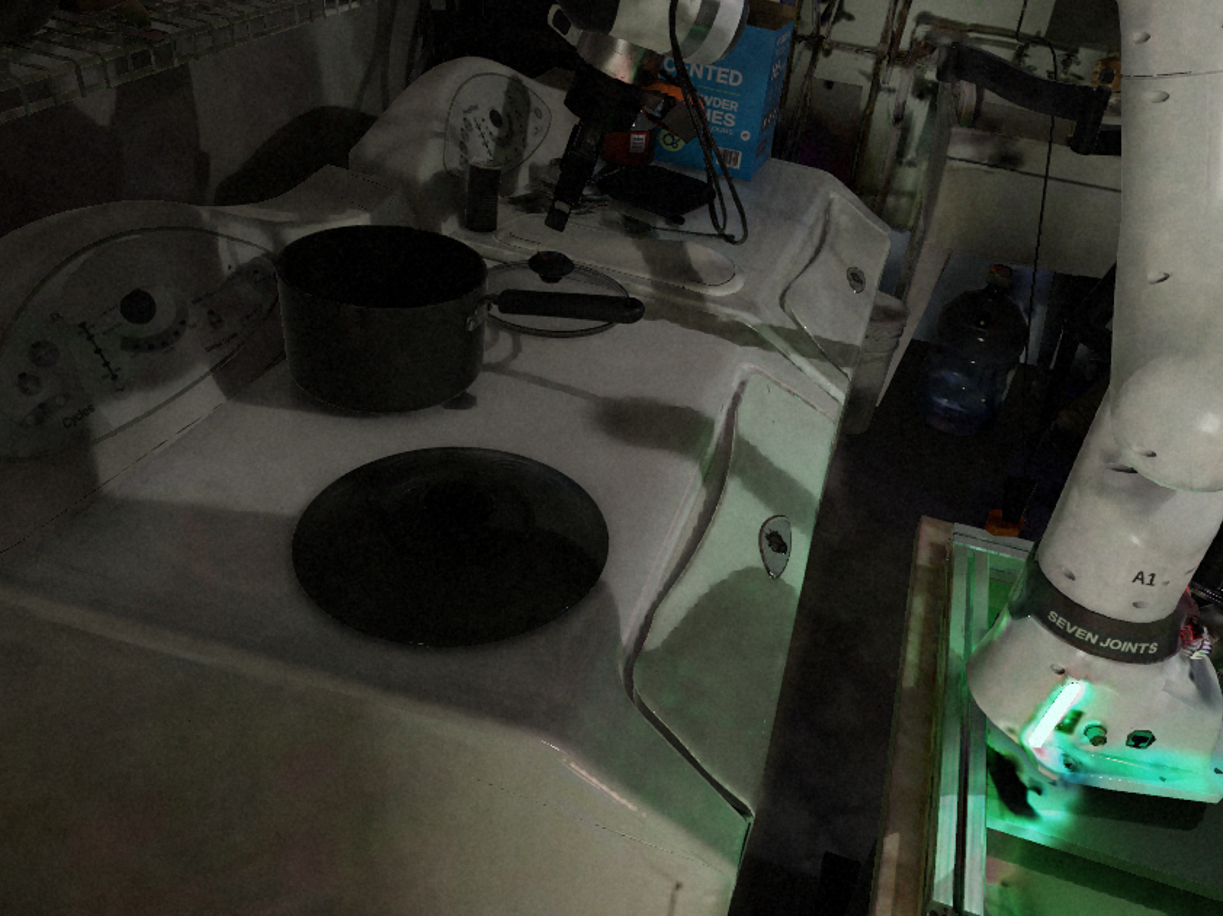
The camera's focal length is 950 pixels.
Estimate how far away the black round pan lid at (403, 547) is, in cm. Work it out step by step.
True size ≈ 24.1 cm
Endpoints: (291, 547), (608, 547)
Size in the image = 608 - 291 = 317 px
Depth = focal length × true size / size in the image = 950 × 24.1 / 317 = 72.2 cm
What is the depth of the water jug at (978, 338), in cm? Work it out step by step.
True size ≈ 50.3 cm
Endpoints: (947, 432), (1003, 264)
Size in the image = √((1003 - 947)² + (432 - 264)²) = 177 px
Depth = focal length × true size / size in the image = 950 × 50.3 / 177 = 270.0 cm
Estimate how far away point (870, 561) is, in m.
2.263
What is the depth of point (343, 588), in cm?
69.3
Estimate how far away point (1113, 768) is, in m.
0.764
